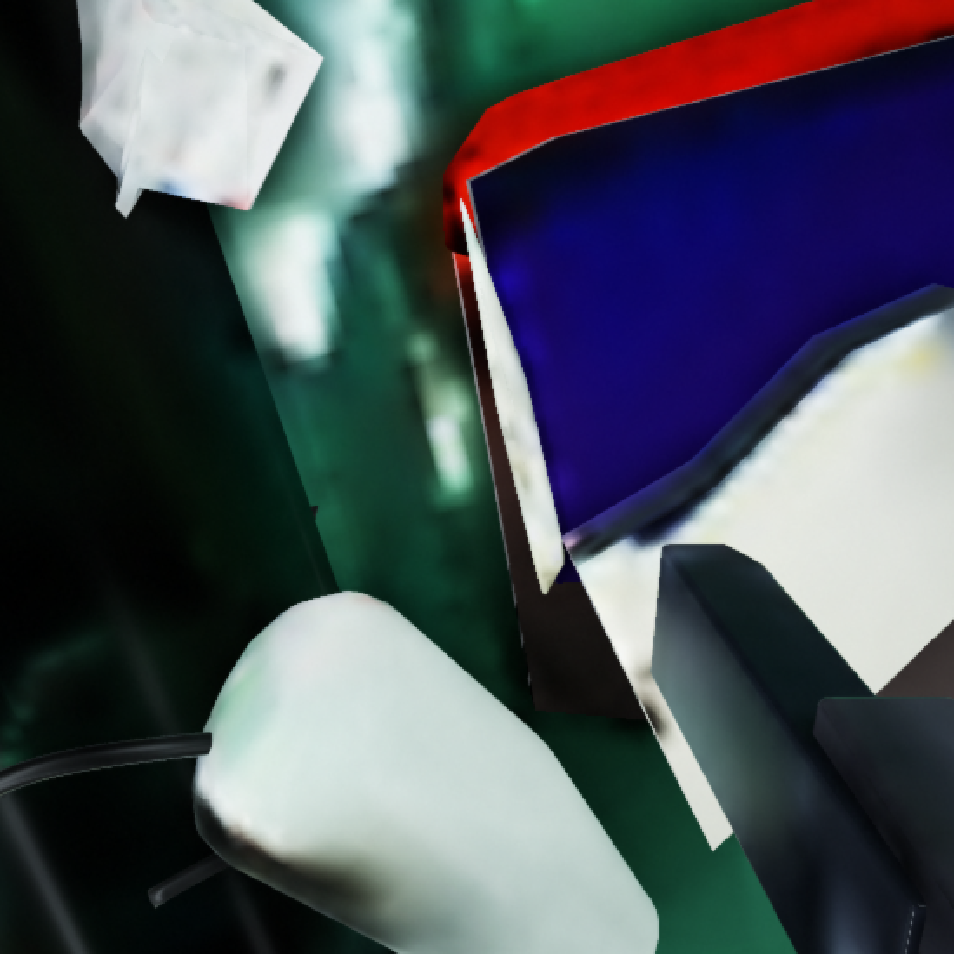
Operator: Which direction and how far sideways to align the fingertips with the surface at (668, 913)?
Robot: It comes to 4.6 inches to the right.
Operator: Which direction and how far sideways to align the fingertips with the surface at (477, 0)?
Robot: It comes to 1.8 inches to the right.
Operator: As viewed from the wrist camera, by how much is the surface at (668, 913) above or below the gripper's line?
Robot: Shift 7.9 inches down to line up.
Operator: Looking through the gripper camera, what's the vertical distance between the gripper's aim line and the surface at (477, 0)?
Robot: Go 2.9 inches up.
